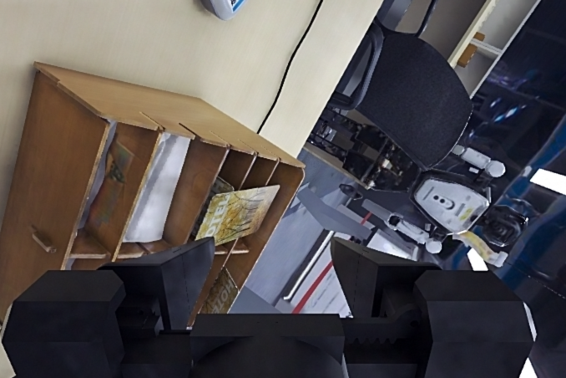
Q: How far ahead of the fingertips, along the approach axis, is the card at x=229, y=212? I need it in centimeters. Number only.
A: 4.4
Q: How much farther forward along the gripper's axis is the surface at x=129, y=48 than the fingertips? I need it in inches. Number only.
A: 2.9
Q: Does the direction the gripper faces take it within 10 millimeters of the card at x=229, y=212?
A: No.
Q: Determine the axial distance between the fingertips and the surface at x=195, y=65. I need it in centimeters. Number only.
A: 13.6
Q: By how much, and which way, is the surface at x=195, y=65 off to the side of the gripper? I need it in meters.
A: left 0.071
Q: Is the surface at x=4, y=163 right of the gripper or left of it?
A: left
